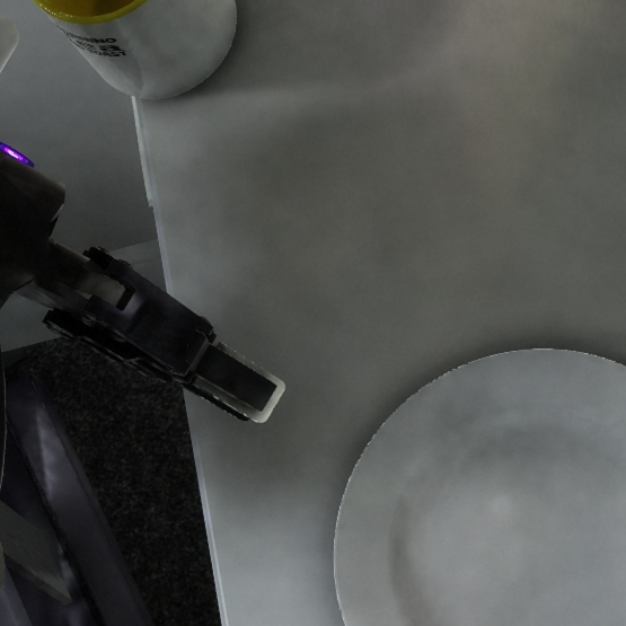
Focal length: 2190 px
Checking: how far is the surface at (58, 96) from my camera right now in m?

about 1.381 m

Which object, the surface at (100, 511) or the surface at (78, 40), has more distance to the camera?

the surface at (100, 511)

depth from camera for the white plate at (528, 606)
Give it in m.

about 0.999 m

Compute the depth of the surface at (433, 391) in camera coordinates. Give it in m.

about 1.027 m

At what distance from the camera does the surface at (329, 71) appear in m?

about 1.113 m

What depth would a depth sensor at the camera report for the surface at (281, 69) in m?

about 1.121 m

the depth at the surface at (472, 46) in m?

about 1.096 m

